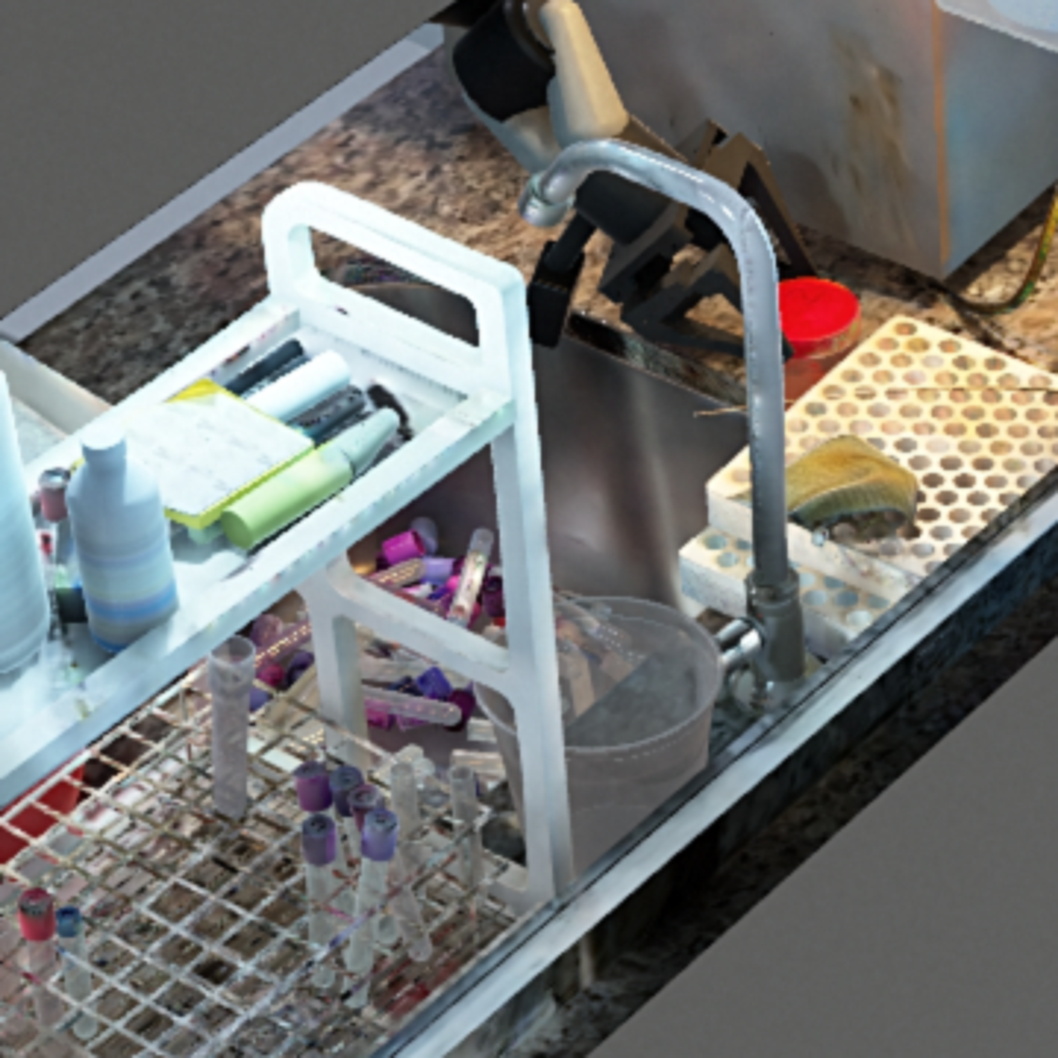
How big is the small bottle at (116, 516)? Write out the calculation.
Actual size ~ 9.6 cm
Edge pixels: (99, 423), (138, 637)
Size in pixels = sqrt((138 - 99)**2 + (637 - 423)**2) = 218 px
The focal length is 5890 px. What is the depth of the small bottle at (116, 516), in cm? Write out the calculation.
Depth = focal length * actual size / size in pixels = 5890 * 9.6 / 218 = 259.4 cm
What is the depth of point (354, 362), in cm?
263.6
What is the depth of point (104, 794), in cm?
276.2
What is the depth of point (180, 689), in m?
2.82
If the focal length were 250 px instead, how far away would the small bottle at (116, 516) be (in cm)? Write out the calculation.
Depth = focal length * actual size / size in pixels = 250 * 9.6 / 218 = 11.0 cm
